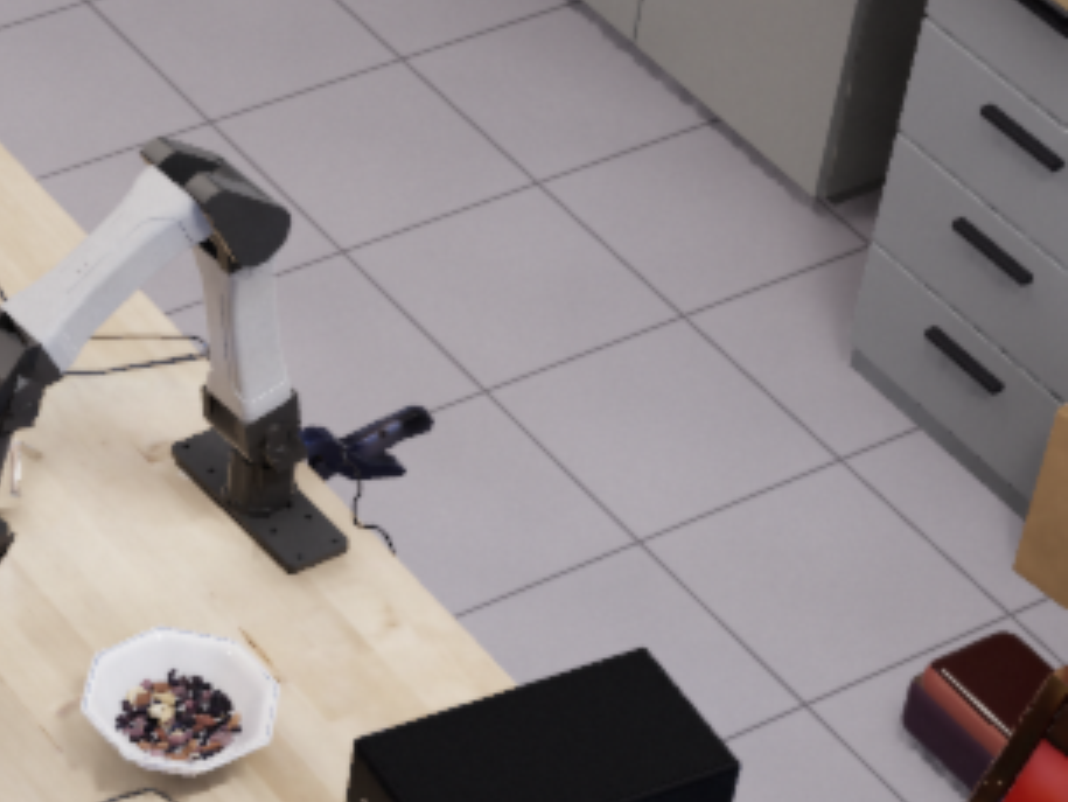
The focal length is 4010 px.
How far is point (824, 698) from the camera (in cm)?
470.4
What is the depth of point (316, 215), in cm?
533.0
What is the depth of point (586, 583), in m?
4.826
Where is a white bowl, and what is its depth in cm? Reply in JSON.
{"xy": [229, 656], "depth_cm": 354.8}
